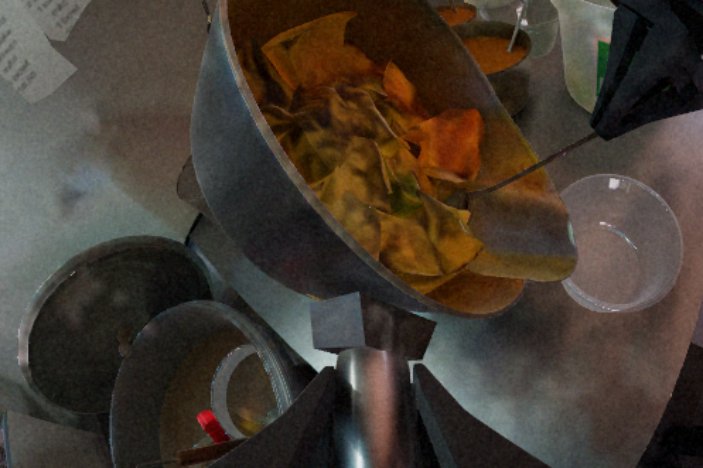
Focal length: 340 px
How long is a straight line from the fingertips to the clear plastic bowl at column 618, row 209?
13.6 inches, roughly.
